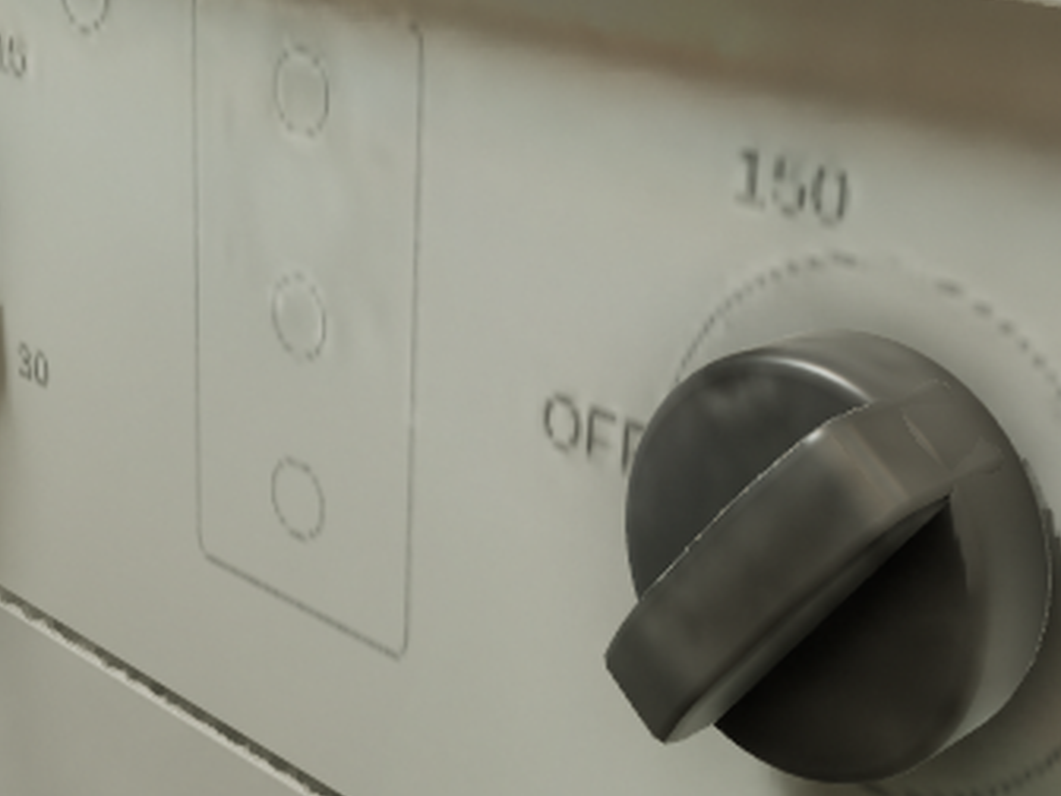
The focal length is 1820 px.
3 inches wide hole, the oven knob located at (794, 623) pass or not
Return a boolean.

True

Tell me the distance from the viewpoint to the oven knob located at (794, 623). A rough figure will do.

~6 inches.

